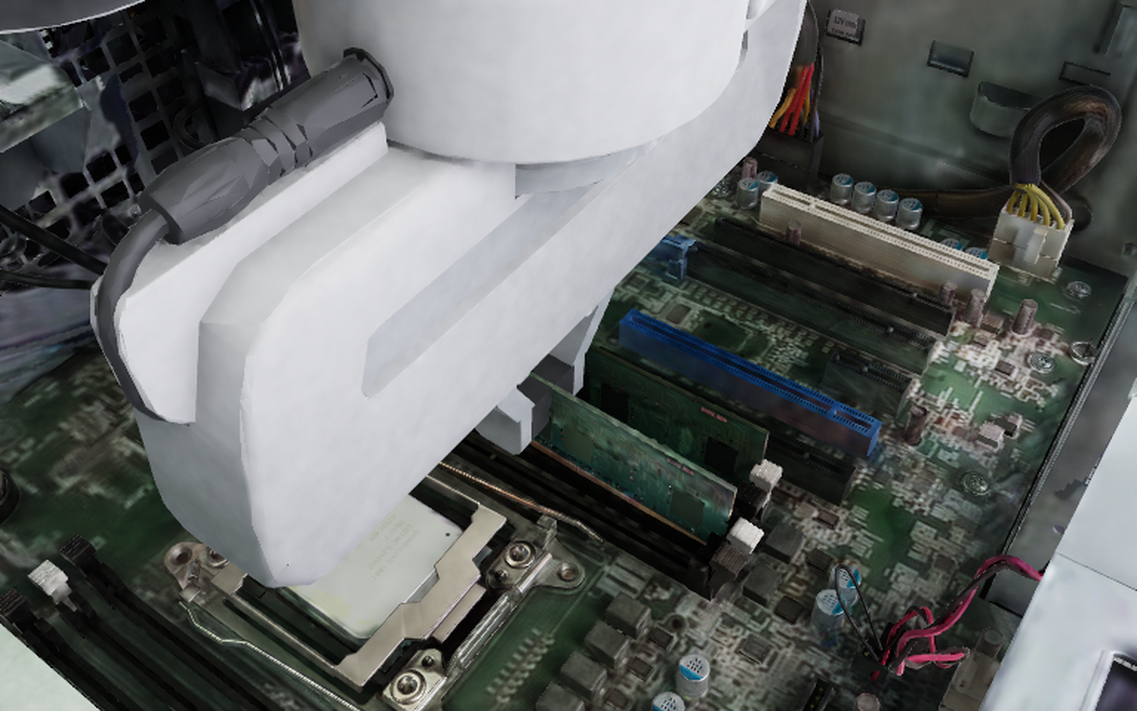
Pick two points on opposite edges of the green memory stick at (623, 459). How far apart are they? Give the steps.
True size ≈ 5.8 cm
Opposite edges: (549, 416), (728, 520)
Apparent size = sqrt((728 - 549)^2 + (520 - 416)^2) = 207 px
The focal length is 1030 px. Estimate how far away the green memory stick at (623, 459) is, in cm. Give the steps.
Distance = focal length * true size / apparent size = 1030 * 5.8 / 207 = 28.9 cm
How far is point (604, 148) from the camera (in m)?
0.181
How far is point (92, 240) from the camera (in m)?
0.409
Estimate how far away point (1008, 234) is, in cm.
35.9
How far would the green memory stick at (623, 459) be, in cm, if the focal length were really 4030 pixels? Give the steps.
Distance = focal length * true size / apparent size = 4030 * 5.8 / 207 = 112.9 cm
